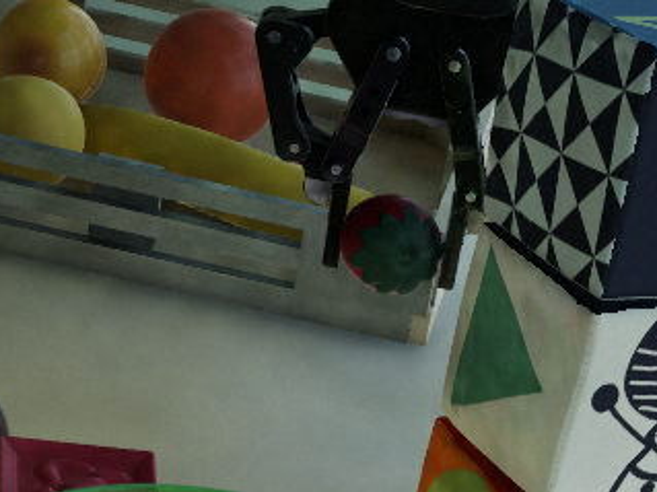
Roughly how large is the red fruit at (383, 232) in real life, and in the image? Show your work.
Actual size ~ 4.2 cm
Edges: (362, 202), (419, 284)
Apparent size = sqrt((419 - 362)**2 + (284 - 202)**2) = 100 px
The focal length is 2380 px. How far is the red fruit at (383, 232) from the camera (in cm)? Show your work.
Distance = focal length * actual size / apparent size = 2380 * 4.2 / 100 = 100.0 cm
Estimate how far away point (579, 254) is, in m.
0.762
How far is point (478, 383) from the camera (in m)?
0.809
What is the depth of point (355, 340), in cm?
109.2
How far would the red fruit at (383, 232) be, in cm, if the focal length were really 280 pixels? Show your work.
Distance = focal length * actual size / apparent size = 280 * 4.2 / 100 = 11.8 cm
